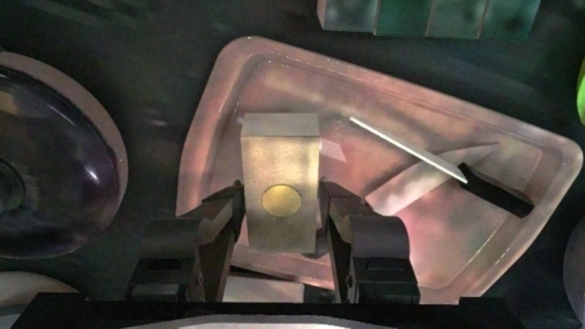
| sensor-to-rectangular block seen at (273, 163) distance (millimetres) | 188 |
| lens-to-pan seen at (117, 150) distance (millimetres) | 206 |
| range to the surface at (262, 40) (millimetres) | 200 |
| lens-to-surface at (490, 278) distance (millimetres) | 285 |
